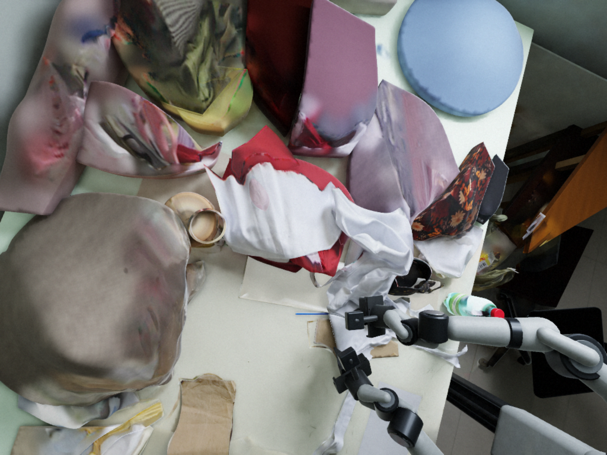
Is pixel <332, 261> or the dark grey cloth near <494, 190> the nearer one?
The nearer one is pixel <332, 261>.

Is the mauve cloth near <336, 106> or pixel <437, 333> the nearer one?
The nearer one is pixel <437, 333>.

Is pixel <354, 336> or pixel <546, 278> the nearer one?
The nearer one is pixel <354, 336>.

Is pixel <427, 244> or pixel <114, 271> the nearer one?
The nearer one is pixel <114, 271>.

